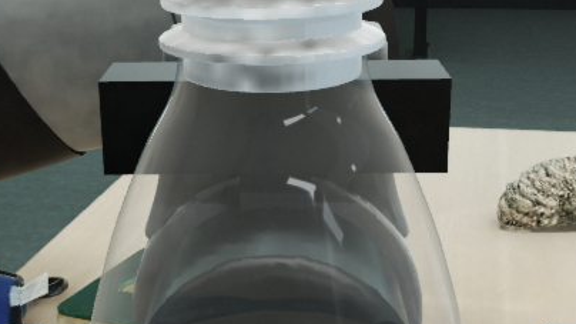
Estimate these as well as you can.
Would you say point 384,53 lies more than 0.1 m from where the camera is? Yes
Which one is closer up, point 516,162 or point 7,139? point 7,139
Estimate the true distance between point 446,196 and point 516,162. Give it in m. Digits only. 0.128
